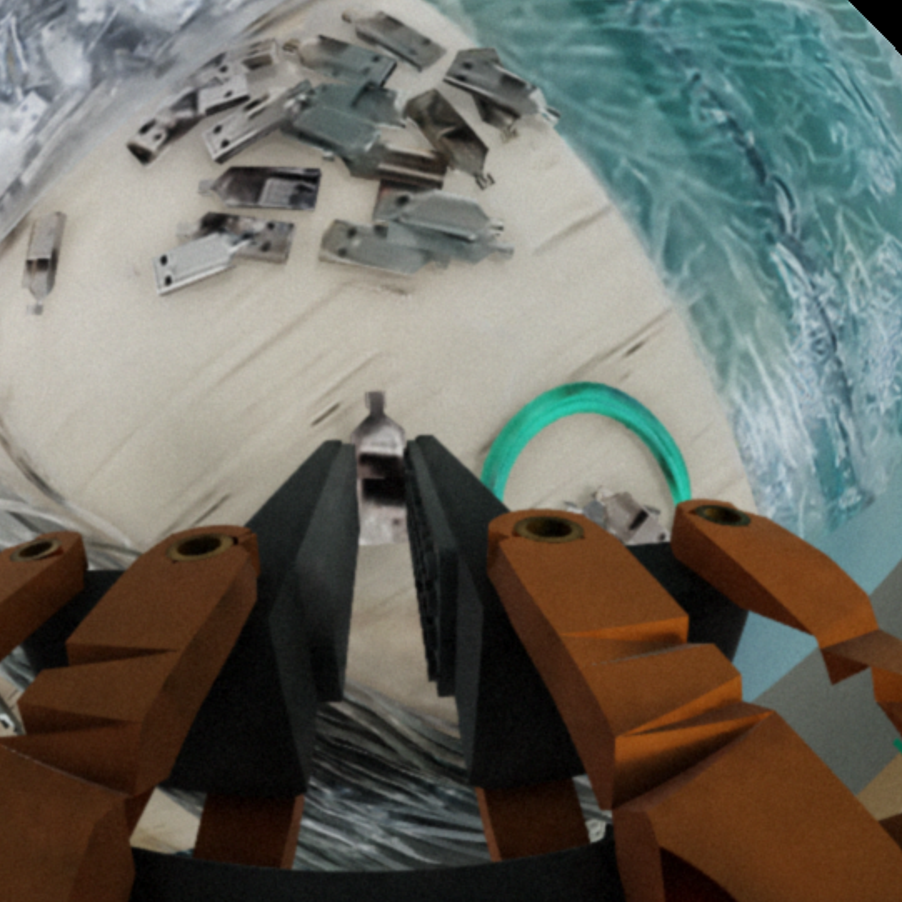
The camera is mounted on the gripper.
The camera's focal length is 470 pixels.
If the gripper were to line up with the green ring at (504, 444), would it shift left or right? right
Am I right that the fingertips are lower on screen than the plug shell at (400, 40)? yes
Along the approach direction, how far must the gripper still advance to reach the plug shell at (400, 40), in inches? 1.1
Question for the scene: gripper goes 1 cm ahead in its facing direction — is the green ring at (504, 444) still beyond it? yes
